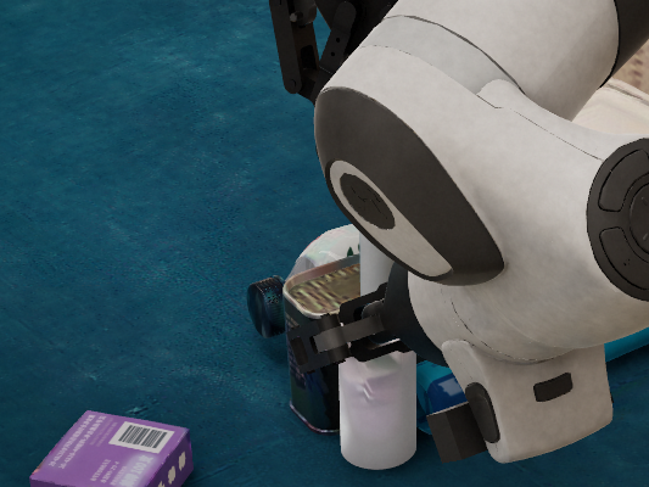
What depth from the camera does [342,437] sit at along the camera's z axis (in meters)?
1.164

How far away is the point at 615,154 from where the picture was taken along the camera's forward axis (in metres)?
0.807

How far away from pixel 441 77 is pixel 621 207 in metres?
0.094

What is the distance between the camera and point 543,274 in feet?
2.716

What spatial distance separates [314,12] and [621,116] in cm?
40.5

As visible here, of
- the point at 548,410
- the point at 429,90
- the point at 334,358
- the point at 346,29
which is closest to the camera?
the point at 429,90

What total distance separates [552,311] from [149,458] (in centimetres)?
36.4

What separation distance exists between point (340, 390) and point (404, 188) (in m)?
0.342

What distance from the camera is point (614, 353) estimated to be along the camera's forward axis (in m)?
1.222

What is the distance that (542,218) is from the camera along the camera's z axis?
812 mm

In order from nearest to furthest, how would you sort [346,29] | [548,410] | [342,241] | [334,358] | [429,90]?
[429,90] < [548,410] < [334,358] < [346,29] < [342,241]

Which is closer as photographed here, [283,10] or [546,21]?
[546,21]

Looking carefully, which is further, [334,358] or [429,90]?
[334,358]

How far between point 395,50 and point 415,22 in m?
0.018

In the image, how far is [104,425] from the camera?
1.162 m

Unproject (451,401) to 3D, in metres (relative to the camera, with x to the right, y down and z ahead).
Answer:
(0.076, 0.094, 1.161)

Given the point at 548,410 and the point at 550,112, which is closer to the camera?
the point at 550,112

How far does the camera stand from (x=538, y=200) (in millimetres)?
811

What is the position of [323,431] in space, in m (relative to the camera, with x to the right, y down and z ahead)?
(-0.001, 0.115, 1.189)

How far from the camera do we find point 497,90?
82.6 cm

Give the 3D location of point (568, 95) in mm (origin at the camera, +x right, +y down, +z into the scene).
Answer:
(107, -65, 856)

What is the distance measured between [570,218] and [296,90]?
0.343 metres

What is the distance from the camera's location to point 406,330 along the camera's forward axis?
0.991 m
